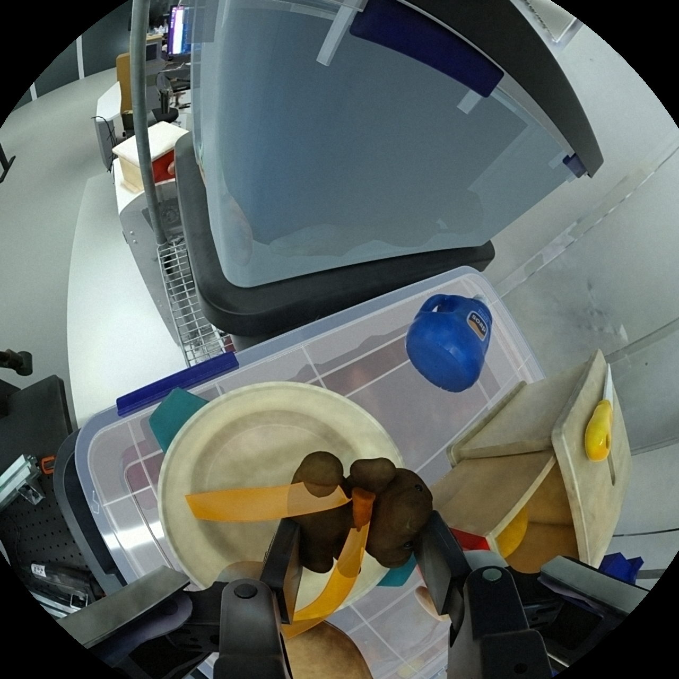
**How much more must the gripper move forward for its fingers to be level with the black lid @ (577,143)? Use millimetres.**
52 mm

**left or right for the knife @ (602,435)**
right

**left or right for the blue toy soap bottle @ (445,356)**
right

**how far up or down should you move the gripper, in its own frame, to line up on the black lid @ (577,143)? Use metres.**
0.28 m up

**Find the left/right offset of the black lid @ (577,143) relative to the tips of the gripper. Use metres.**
0.24 m right

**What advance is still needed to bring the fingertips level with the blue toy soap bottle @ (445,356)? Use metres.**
0.10 m

